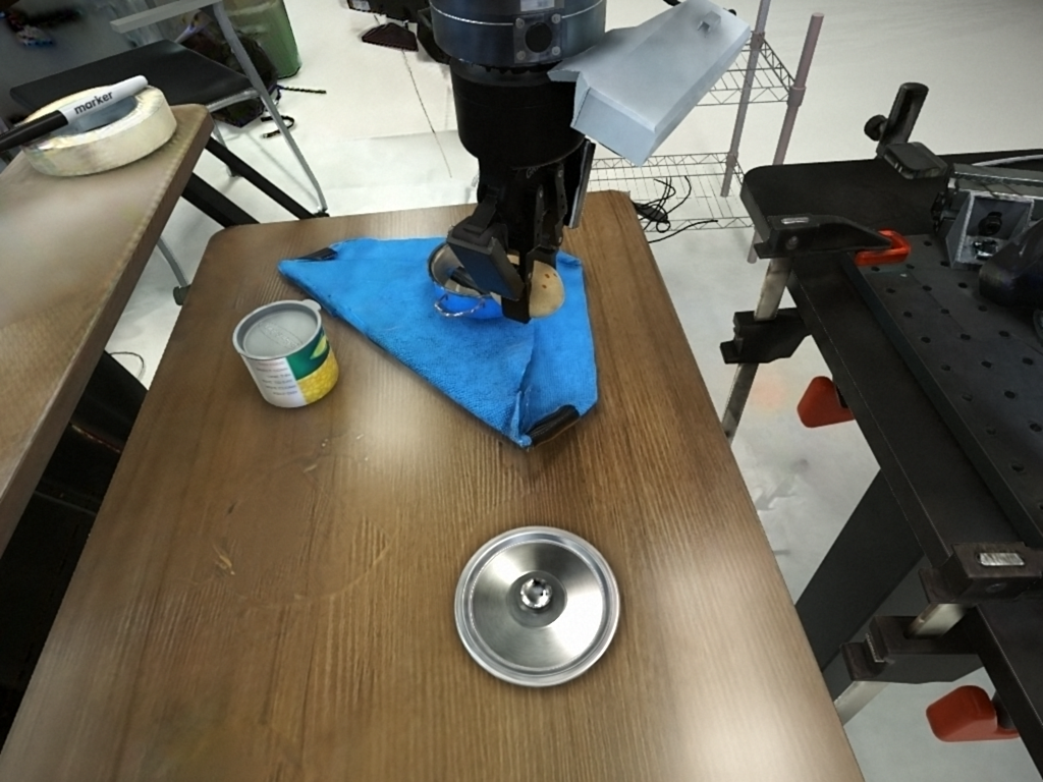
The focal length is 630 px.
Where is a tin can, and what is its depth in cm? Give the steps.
Position in the image: (318, 375)
Endpoints: (256, 385), (335, 357)
Span in the image = √((335 - 256)² + (385 - 357)²) = 84 px
Physical span ≈ 6.2 cm
Distance = focal length × physical span / span in the image = 630 × 6.2 / 84 = 46.5 cm
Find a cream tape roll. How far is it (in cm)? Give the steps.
Position in the image: (125, 142)
Endpoints: (39, 170), (169, 109)
Span in the image = √((169 - 39)² + (170 - 109)²) = 144 px
Physical span ≈ 11.0 cm
Distance = focal length × physical span / span in the image = 630 × 11.0 / 144 = 48.1 cm
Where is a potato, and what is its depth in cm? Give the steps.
Position in the image: (549, 298)
Endpoints: (546, 263), (546, 316)
Span in the image = 316 - 263 = 53 px
Physical span ≈ 3.7 cm
Distance = focal length × physical span / span in the image = 630 × 3.7 / 53 = 44.0 cm
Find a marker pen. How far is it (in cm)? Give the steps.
Position in the image: (97, 98)
Endpoints: (65, 115), (146, 79)
Span in the image = √((146 - 65)² + (115 - 79)²) = 89 px
Physical span ≈ 7.5 cm
Distance = focal length × physical span / span in the image = 630 × 7.5 / 89 = 53.1 cm
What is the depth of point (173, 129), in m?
0.537
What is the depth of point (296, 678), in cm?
35.8
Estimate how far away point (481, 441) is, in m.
0.465
